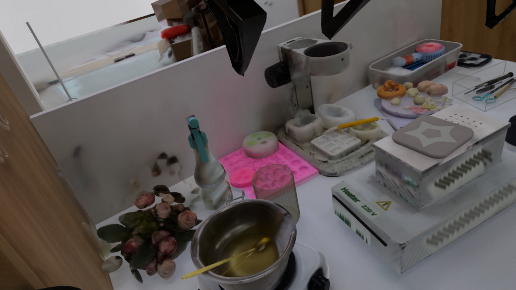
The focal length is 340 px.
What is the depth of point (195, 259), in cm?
36.8
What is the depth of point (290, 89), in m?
0.716
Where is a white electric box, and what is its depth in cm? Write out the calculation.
Position in the image: (416, 189)
Edge pixels: (352, 230), (506, 134)
Size in pixels = sqrt((506 - 352)^2 + (230 - 134)^2) = 181 px
Actual size ≈ 23.3 cm
Depth = focal length * actual size / size in pixels = 340 * 23.3 / 181 = 43.8 cm
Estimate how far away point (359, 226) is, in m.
0.464
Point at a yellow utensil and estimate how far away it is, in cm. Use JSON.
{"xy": [264, 242], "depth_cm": 42.0}
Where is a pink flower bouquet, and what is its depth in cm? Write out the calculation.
Position in the image: (140, 236)
Edge pixels: (126, 260), (185, 207)
Size in pixels = sqrt((185 - 126)^2 + (260 - 207)^2) = 79 px
Actual size ≈ 12.0 cm
Depth = focal length * actual size / size in pixels = 340 * 12.0 / 79 = 51.6 cm
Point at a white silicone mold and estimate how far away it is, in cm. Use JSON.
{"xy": [331, 141], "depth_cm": 67.0}
